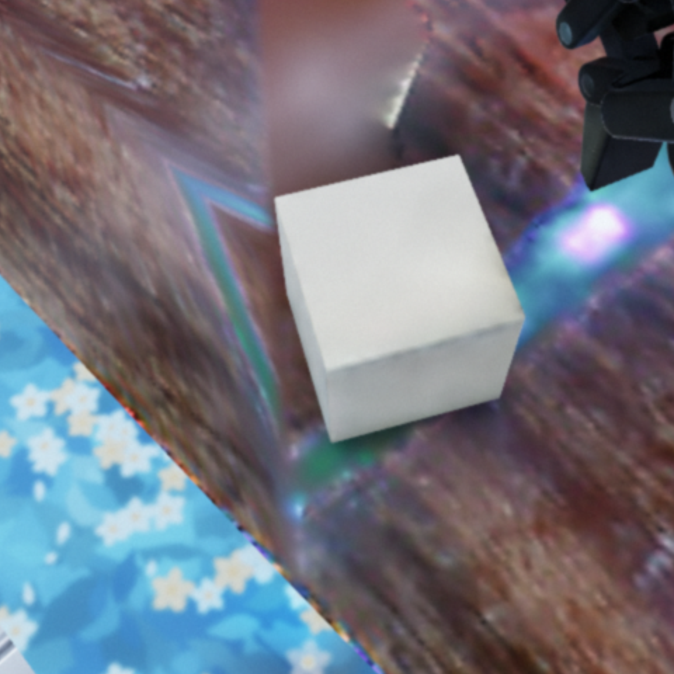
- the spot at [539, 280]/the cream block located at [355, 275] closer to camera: the cream block located at [355, 275]
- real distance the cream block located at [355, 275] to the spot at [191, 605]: 11.4 centimetres
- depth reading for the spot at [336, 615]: 30.3 centimetres
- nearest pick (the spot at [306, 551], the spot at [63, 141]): the spot at [306, 551]
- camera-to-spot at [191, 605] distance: 30.6 centimetres
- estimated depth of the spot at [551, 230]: 36.6 centimetres
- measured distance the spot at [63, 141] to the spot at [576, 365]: 21.4 centimetres
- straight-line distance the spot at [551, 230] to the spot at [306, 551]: 14.9 centimetres
